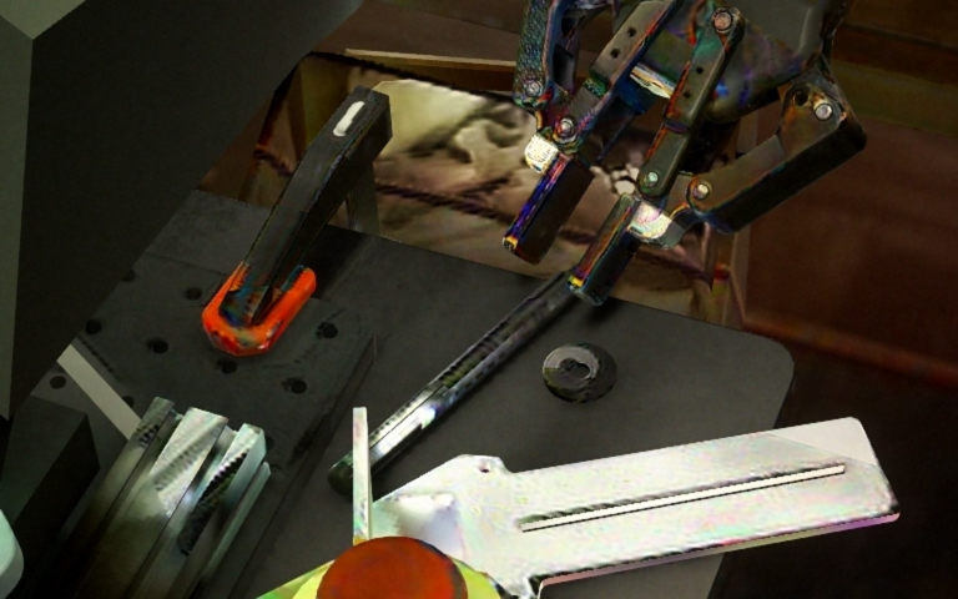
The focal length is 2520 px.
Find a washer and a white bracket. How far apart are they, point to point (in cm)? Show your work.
Washer: pixel (586, 358), depth ≈ 84.7 cm
White bracket: pixel (442, 511), depth ≈ 80.3 cm
Offset in the image plane ≈ 6.7 cm
Depth offset = 84.7 - 80.3 = 4.4 cm
Distance = √(offset in the image plane² + depth offset²) = √(6.7² + 4.4²) = 8.0 cm
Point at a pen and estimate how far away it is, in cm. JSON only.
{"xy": [433, 399], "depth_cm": 82.7}
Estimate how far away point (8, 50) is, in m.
0.439
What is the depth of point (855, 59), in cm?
93.5
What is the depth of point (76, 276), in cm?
47.8
